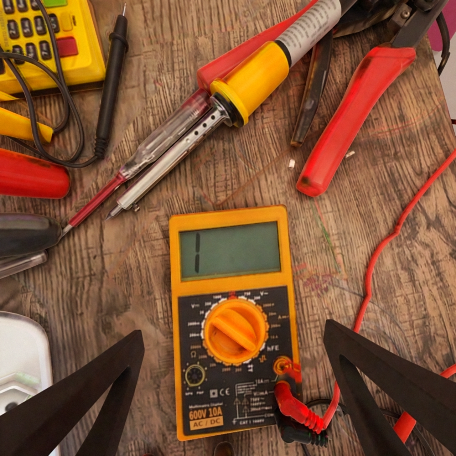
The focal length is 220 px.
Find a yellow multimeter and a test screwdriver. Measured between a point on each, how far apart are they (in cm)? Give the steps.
Yellow multimeter: at (234, 327), depth ≈ 12.3 cm
Test screwdriver: at (189, 114), depth ≈ 14.2 cm
Offset across the image ≈ 13.3 cm
Depth offset = 14.2 - 12.3 = 1.9 cm
Distance = sqrt(offset across the image^2 + depth offset^2) = sqrt(13.3^2 + 1.9^2) = 13.4 cm
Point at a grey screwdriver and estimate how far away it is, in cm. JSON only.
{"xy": [12, 236], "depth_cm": 11.8}
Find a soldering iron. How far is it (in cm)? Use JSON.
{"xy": [264, 66], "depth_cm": 12.6}
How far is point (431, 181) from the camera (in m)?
0.149
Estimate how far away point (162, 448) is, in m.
0.139
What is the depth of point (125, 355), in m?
0.088
